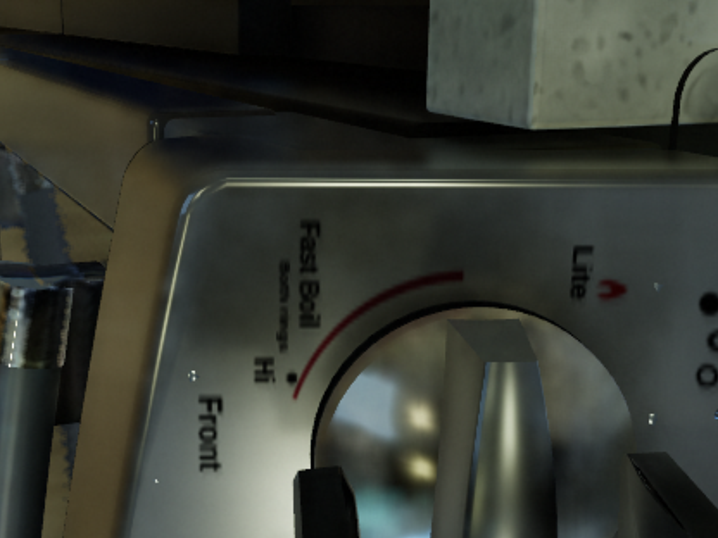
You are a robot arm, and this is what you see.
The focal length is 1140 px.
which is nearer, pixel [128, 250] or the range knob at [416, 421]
The range knob at [416, 421] is in front.
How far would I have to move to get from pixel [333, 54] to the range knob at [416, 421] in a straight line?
Roughly 223 mm.
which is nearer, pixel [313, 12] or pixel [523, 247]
Pixel [523, 247] is closer.
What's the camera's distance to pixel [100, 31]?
580 mm, roughly.
